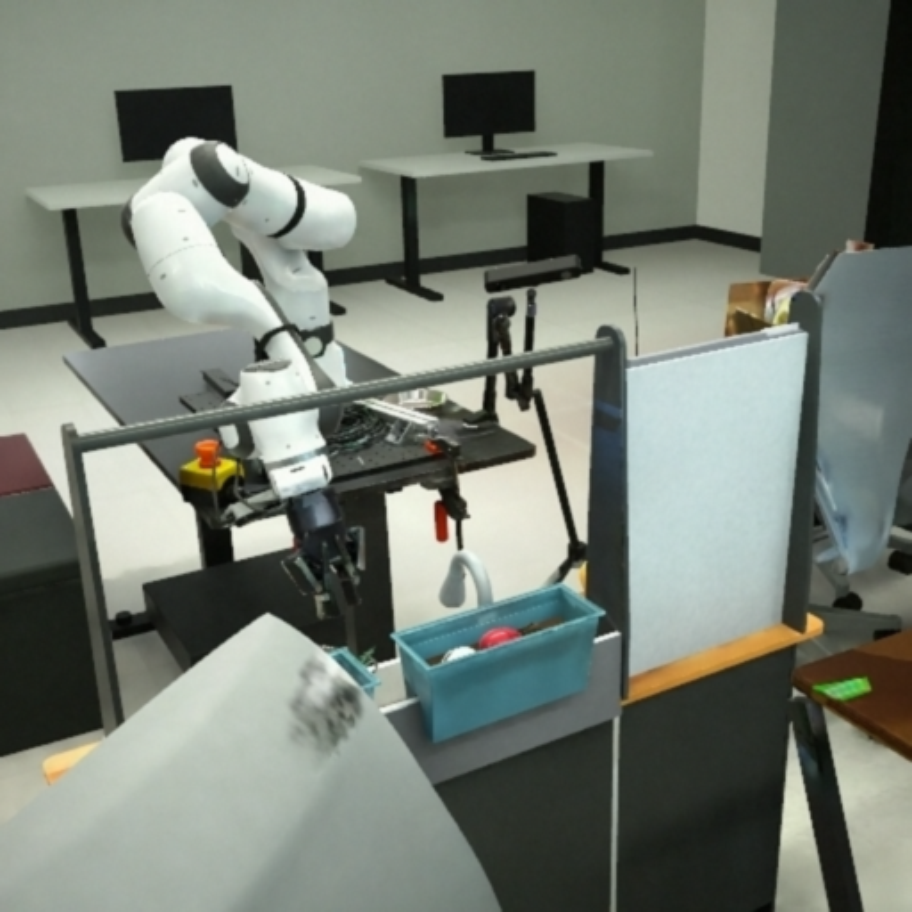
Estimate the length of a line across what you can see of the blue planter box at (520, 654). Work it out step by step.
Physical span ≈ 25.4 cm
Endpoints: (406, 690), (594, 632)
Span in the image = √((594 - 406)² + (690 - 632)²) = 197 px
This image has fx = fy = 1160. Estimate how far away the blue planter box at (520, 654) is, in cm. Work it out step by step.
Distance from the camera = focal length · physical span / span in the image = 1160 · 25.4 / 197 = 149.6 cm
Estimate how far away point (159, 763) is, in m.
0.747
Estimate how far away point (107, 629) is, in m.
1.202
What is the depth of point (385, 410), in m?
2.124
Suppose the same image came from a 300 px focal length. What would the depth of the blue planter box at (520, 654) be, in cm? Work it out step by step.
Distance from the camera = focal length · physical span / span in the image = 300 · 25.4 / 197 = 38.7 cm
